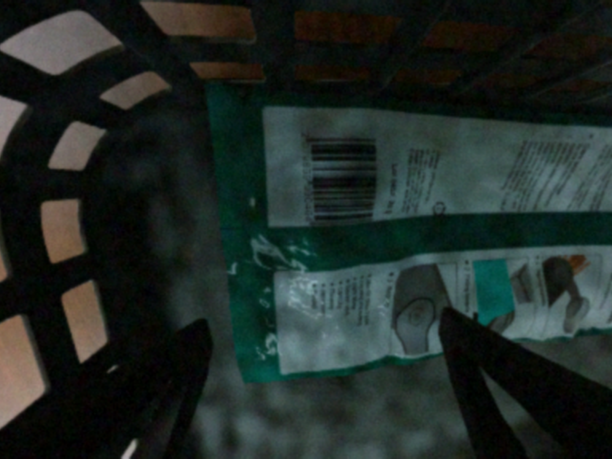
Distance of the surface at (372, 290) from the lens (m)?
approx. 0.120 m
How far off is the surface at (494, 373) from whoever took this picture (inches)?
approx. 2.4 in
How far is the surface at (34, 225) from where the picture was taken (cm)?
approx. 8.5 cm
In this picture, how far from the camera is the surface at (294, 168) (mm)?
approx. 104 mm
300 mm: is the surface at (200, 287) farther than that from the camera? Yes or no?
no
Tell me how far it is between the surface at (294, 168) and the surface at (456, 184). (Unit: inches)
approx. 3.2 in
